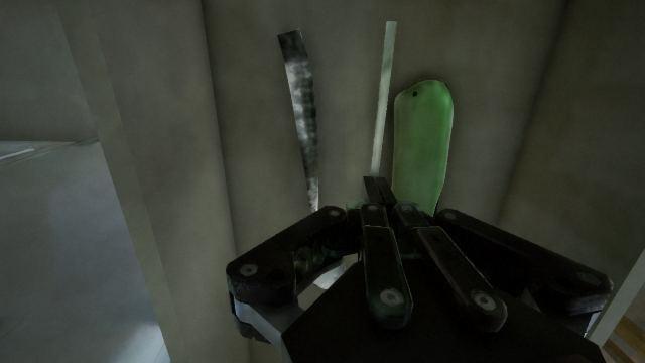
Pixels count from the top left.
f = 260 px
In camera coordinates, the grey spoon at (287, 44) has a depth of 152 mm.
Of the pair the spot at pixel (439, 24) and the spot at pixel (127, 330), the one farther out is the spot at pixel (127, 330).
The vector from the spot at pixel (127, 330) to the grey spoon at (287, 44) has a length of 270 mm.
